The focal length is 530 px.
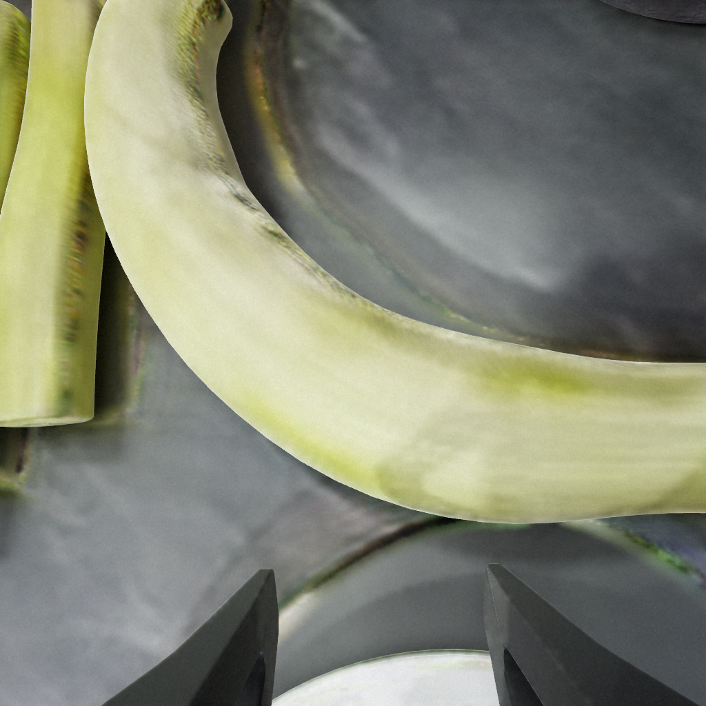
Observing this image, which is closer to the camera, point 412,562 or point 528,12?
point 412,562

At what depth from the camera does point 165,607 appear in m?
0.174

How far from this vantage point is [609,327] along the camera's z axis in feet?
0.609

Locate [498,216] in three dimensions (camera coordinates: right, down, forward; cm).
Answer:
(5.3, -5.0, 19.6)

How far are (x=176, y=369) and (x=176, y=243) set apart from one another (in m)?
0.062

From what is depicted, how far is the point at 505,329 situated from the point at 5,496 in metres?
0.182

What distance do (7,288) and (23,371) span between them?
2.7 centimetres

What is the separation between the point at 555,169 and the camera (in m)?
0.199

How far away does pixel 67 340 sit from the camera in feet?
0.552

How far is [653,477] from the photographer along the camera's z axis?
0.138 m

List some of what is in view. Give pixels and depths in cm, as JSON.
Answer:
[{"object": "long curved green gourd", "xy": [165, 215], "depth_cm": 14.5}]

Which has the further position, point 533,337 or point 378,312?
point 533,337

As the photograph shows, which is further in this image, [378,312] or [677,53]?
[677,53]

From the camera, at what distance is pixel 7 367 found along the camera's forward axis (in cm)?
16.2

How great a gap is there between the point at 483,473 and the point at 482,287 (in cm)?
7.9

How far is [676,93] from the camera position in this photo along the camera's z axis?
0.665ft

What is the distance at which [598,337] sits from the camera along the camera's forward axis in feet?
0.607

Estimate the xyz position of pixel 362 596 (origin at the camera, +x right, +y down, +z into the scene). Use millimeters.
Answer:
(3, 78, 172)
